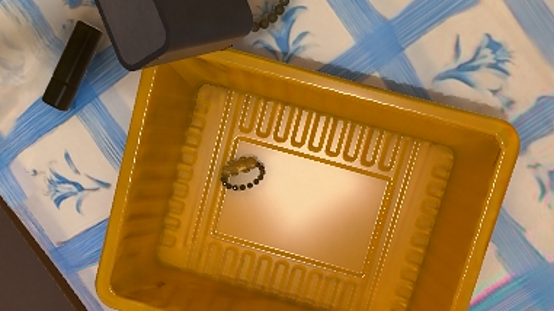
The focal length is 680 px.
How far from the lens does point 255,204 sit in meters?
0.56

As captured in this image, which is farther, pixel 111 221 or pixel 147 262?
pixel 147 262

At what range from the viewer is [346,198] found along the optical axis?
0.56 m

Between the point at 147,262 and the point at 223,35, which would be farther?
the point at 147,262

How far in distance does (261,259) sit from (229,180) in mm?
72

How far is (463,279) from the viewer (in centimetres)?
48.9

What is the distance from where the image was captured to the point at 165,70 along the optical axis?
20.11 inches

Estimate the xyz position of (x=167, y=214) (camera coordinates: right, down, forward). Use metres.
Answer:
(-0.093, 0.050, 0.571)

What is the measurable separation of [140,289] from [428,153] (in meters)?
0.26

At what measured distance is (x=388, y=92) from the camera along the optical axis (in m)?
0.48

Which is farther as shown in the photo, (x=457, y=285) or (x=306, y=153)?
(x=306, y=153)

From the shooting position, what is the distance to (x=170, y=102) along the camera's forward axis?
1.742 ft

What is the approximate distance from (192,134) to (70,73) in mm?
111

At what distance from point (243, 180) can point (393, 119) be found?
13.5cm

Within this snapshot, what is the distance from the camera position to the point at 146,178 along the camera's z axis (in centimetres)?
52.8

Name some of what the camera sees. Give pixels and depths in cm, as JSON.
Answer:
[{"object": "black cosmetic tube", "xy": [83, 38], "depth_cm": 54.8}, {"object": "bead bracelet", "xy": [239, 164], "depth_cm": 55.3}, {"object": "orange plastic tray", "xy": [372, 169], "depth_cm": 55.2}]

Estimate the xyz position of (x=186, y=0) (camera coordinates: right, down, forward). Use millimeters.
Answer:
(-48, -82, 362)

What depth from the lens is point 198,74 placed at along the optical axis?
21.47 inches
